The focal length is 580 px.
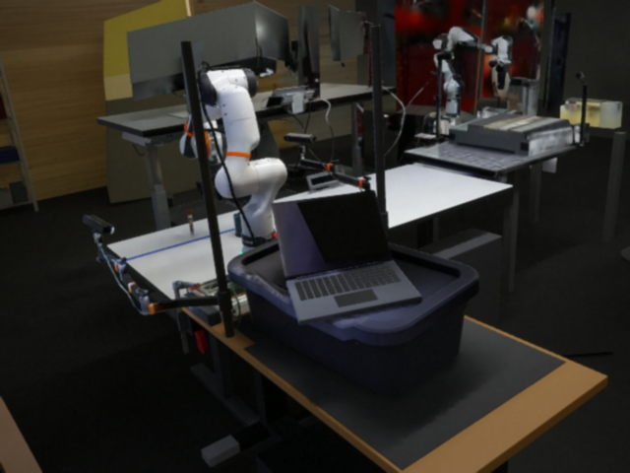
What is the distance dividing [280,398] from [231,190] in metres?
0.90

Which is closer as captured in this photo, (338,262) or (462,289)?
(462,289)

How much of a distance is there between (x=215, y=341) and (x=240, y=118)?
111.1 centimetres

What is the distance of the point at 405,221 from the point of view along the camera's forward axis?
102.32 inches

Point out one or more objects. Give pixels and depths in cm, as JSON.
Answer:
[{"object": "laptop", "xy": [327, 233], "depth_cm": 161.4}]

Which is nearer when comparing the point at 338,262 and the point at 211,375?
the point at 338,262

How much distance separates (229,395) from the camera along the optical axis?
2.67 meters

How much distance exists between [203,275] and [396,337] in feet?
3.60

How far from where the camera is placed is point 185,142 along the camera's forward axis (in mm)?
2250

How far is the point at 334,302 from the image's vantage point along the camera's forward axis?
142.8 centimetres

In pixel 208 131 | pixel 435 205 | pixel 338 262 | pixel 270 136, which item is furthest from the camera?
pixel 270 136

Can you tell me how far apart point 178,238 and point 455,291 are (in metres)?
1.53

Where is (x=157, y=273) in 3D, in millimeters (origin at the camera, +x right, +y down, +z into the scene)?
(-607, 143, 2239)

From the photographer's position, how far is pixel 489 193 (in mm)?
2894

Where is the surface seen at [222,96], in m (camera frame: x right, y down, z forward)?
(-0.300, -0.457, 1.889)

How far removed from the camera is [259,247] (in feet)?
5.87

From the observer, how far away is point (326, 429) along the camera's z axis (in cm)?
208.7

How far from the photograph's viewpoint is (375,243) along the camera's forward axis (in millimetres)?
1614
